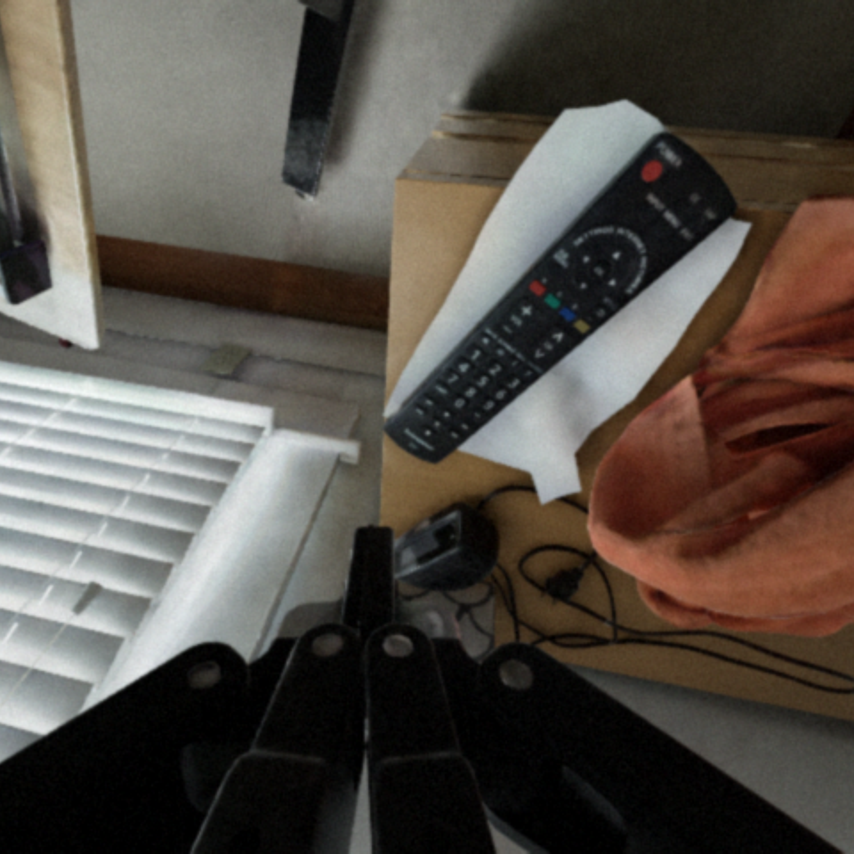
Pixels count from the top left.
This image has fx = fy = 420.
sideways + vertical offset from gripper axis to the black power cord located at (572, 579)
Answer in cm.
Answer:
Right by 16.5 centimetres, then down by 17.2 centimetres
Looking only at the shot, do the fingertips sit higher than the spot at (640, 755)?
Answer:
Yes
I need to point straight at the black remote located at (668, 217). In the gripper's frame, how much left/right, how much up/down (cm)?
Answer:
Right by 12.5 centimetres, then up by 10.2 centimetres
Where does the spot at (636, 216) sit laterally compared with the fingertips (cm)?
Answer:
Right by 11.2 centimetres
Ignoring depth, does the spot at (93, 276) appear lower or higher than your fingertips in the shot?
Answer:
Higher
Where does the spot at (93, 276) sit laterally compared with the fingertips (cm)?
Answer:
Left by 22.8 centimetres
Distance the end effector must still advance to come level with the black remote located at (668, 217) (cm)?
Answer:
10.1 centimetres
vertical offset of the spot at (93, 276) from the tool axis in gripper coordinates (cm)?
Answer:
Up by 8.3 centimetres
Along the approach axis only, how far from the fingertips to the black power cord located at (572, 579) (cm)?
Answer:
21.7 centimetres
